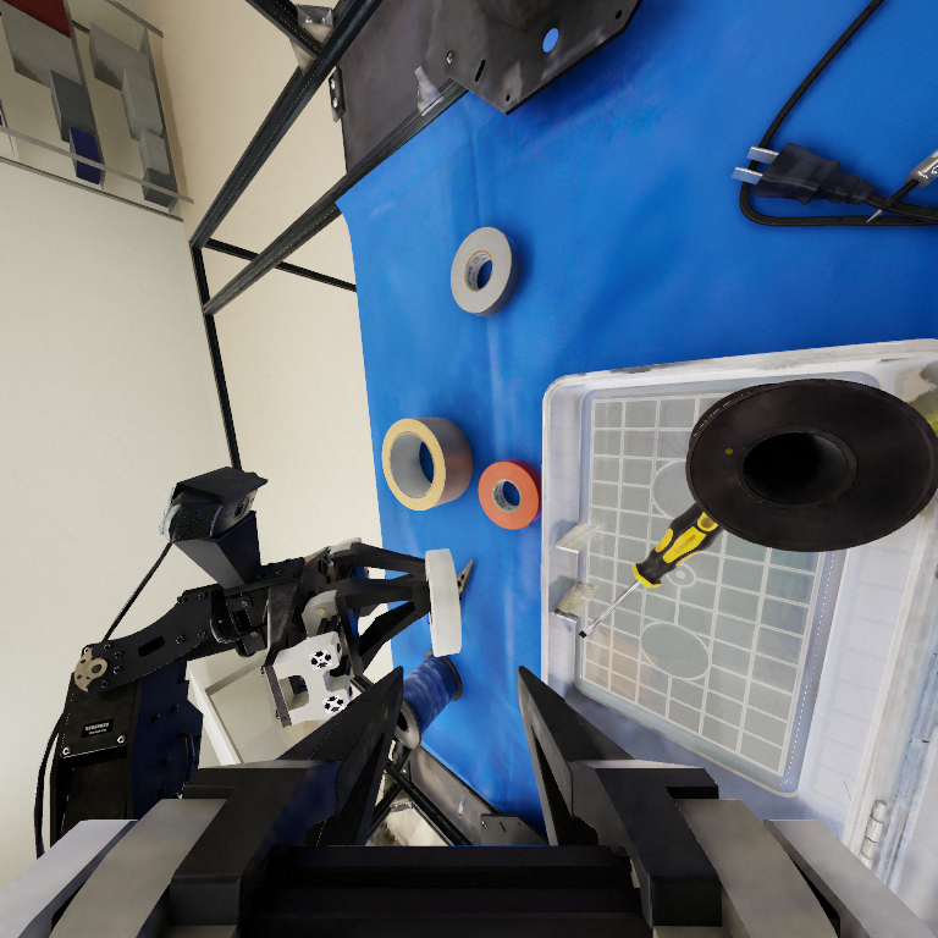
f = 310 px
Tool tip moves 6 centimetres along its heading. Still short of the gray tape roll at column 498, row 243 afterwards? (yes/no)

yes

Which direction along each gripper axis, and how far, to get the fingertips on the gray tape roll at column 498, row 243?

right 3.1 centimetres, up 30.4 centimetres, forward 13.7 centimetres

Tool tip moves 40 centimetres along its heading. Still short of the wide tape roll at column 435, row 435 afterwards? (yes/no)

no

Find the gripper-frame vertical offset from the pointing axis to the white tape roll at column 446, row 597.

up 1.2 centimetres

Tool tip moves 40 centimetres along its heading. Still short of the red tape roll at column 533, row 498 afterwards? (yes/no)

no

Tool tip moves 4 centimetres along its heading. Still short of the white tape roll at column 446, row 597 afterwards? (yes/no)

yes

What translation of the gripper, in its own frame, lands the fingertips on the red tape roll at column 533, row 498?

right 6.8 centimetres, up 6.9 centimetres, forward 16.7 centimetres

